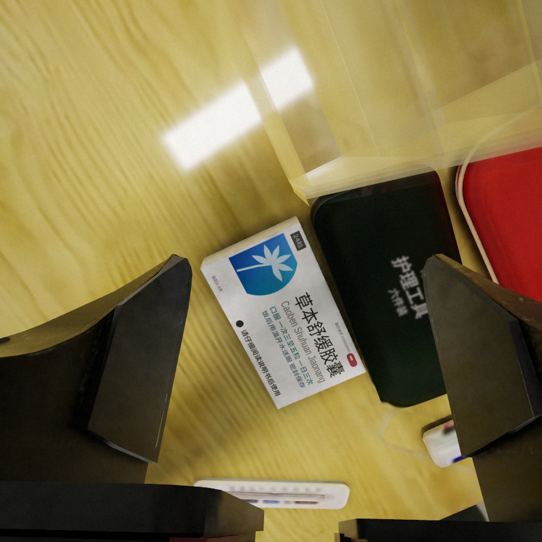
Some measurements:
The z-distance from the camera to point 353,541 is 3.5 inches.
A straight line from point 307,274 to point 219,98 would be 5.1 inches long.
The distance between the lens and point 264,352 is 12.0 inches.
